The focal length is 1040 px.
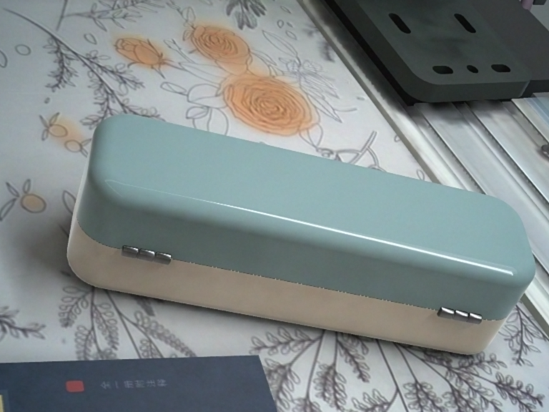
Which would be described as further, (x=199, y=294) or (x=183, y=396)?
(x=199, y=294)

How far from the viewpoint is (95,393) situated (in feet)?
0.944

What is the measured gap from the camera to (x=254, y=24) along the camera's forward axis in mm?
473

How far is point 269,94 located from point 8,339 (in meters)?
0.175

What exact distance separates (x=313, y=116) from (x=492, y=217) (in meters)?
0.112

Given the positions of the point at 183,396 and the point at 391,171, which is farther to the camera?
the point at 391,171

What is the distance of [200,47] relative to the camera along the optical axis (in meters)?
0.446

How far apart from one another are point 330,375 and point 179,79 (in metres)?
0.152

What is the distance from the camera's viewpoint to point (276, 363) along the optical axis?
327mm

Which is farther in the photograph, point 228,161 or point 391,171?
point 391,171

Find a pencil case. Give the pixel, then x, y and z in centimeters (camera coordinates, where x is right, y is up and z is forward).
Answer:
[354, 267], at (2.5, -1.9, 32.1)

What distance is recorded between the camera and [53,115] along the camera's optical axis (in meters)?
0.382

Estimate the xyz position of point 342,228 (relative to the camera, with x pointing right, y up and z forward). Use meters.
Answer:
(0.021, -0.007, 0.318)

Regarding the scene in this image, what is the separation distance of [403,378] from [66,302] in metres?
0.110

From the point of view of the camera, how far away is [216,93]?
1.393ft

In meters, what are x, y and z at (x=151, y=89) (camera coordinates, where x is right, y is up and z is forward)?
(-0.048, 0.046, 0.413)

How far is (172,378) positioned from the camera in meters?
0.300

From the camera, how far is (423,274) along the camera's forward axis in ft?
1.064
